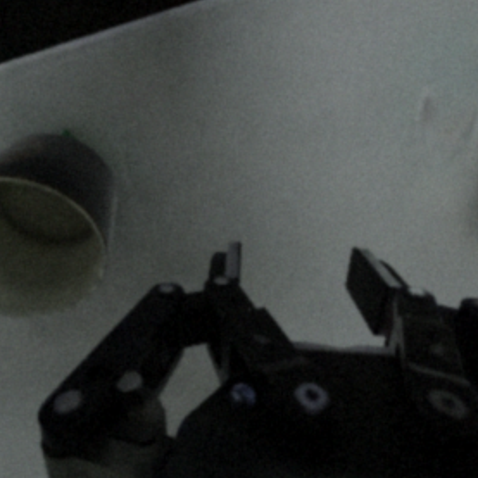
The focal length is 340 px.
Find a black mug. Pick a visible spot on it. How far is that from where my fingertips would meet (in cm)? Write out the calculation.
Where the fingertips would meet: pixel (295, 261), depth ≈ 16.6 cm
Black mug: pixel (31, 232), depth ≈ 26.0 cm
Ahead = object depth - fingertip depth = 26.0 - 16.6 = 9.4 cm
Right of the fingertips ≈ -18.0 cm
Down from the fingertips ≈ -1.2 cm
Distance = √(ahead² + right² + down²) = √(9.4² + (-18.0)² + (-1.2)²) = 20.3 cm
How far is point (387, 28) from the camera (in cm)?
28.6
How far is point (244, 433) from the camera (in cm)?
6.5
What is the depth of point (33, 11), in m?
0.95
